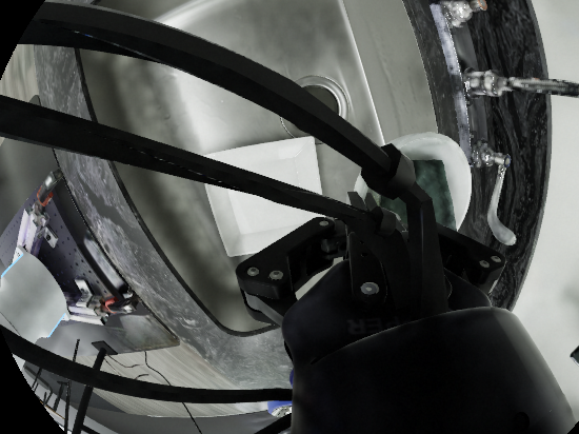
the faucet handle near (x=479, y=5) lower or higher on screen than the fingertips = higher
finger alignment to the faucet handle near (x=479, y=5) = 151 mm right, then 210 mm up
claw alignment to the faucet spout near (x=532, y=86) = 187 mm right, then 119 mm up
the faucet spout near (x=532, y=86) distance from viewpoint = 143 mm
